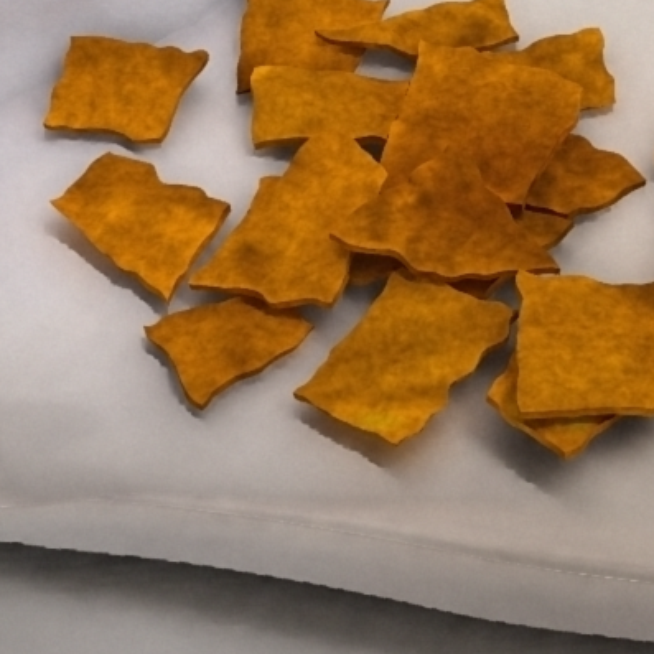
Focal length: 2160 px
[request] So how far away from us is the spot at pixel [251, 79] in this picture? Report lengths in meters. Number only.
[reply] 0.330
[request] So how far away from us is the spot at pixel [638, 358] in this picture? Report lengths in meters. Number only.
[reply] 0.288
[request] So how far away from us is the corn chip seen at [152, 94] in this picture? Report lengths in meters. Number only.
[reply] 0.331
